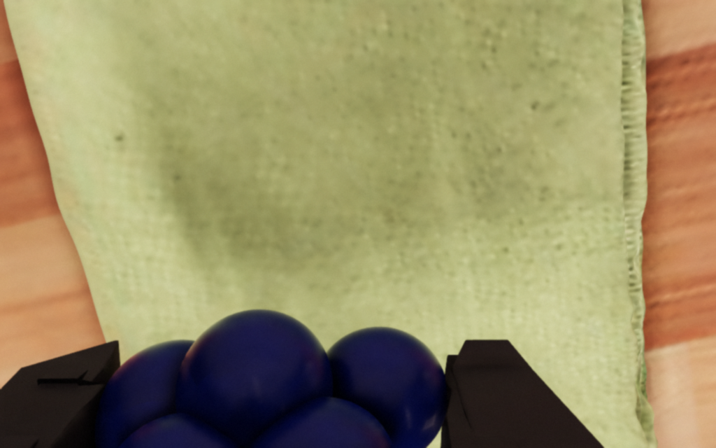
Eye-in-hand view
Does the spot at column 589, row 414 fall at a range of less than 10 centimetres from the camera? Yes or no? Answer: no
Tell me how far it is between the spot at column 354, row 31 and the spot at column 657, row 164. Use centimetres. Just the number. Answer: 6.3
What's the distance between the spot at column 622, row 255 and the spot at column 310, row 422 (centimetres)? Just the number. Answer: 7.4
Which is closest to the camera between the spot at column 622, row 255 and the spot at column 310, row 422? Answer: spot at column 310, row 422
